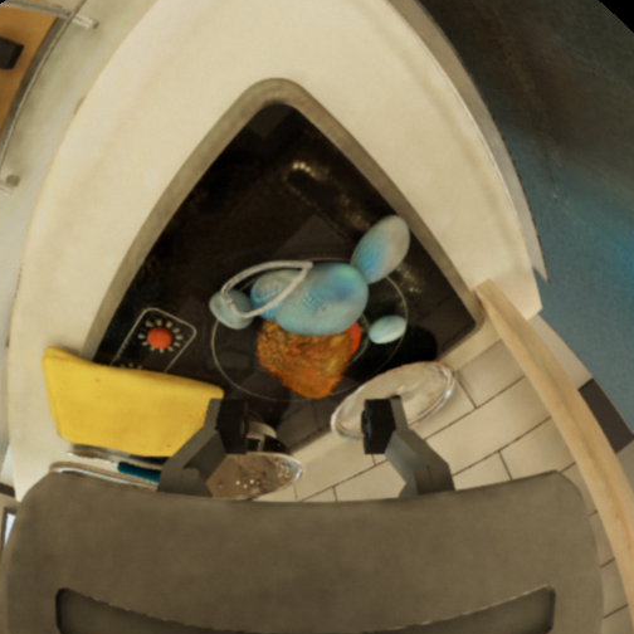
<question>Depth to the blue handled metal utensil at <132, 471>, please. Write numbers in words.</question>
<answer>Two hundred sixteen millimetres</answer>
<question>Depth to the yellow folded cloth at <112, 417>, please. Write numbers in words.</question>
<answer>One hundred sixty-five millimetres</answer>
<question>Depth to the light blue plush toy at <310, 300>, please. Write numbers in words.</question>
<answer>One hundred seventeen millimetres</answer>
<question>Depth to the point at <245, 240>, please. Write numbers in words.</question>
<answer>One hundred twenty-one millimetres</answer>
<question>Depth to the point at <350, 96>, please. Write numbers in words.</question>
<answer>Ninety-four millimetres</answer>
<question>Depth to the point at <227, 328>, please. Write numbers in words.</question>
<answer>One hundred forty-nine millimetres</answer>
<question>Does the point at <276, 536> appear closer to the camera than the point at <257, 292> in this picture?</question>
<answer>Yes</answer>
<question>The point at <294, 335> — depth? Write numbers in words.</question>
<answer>One hundred thirty-seven millimetres</answer>
